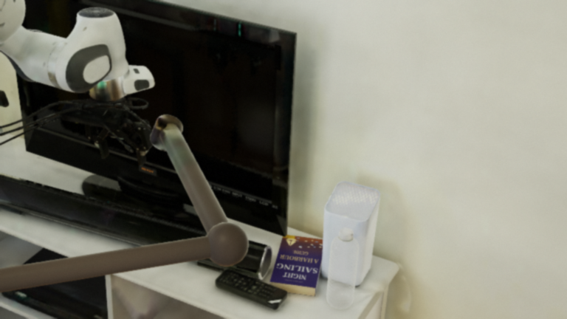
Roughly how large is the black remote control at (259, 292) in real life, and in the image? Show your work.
True span ~ 16.4 cm
Edge pixels: (217, 277), (284, 301)
Apparent span = sqrt((284 - 217)**2 + (301 - 277)**2) = 71 px
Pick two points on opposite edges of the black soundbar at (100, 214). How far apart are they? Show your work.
True span ~ 7.8 cm
Edge pixels: (96, 232), (104, 200)
Apparent span = sqrt((104 - 96)**2 + (232 - 200)**2) = 33 px
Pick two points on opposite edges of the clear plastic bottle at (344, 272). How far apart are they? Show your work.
True span ~ 6.0 cm
Edge pixels: (328, 271), (356, 274)
Apparent span = sqrt((356 - 328)**2 + (274 - 271)**2) = 28 px
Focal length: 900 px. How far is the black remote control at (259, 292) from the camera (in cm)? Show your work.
Distance from the camera = focal length * true span / apparent span = 900 * 16.4 / 71 = 207.9 cm
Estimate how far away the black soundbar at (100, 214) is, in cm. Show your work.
Distance from the camera = focal length * true span / apparent span = 900 * 7.8 / 33 = 212.7 cm
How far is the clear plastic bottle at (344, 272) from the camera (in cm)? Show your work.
Distance from the camera = focal length * true span / apparent span = 900 * 6.0 / 28 = 192.9 cm
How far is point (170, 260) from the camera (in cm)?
102.6
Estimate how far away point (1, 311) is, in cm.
262.6
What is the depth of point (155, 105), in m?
2.149
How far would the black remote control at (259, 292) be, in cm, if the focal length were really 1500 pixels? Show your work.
Distance from the camera = focal length * true span / apparent span = 1500 * 16.4 / 71 = 346.5 cm
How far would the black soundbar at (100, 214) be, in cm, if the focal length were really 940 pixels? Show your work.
Distance from the camera = focal length * true span / apparent span = 940 * 7.8 / 33 = 222.2 cm
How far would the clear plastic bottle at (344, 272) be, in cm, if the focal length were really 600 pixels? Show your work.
Distance from the camera = focal length * true span / apparent span = 600 * 6.0 / 28 = 128.6 cm
